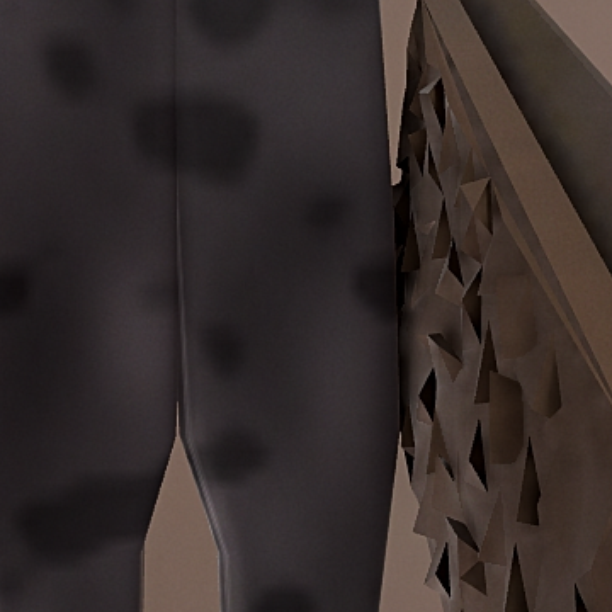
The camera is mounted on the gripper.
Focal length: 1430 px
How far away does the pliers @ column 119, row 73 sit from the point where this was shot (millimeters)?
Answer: ~77 millimeters.
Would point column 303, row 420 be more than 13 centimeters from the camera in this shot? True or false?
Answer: False.
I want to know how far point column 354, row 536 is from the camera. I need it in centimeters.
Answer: ~8.3 centimeters.
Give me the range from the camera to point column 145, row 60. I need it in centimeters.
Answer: ~7.7 centimeters.
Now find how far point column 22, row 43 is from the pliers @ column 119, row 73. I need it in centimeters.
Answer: ~0.6 centimeters.
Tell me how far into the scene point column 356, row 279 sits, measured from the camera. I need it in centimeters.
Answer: ~8.0 centimeters.
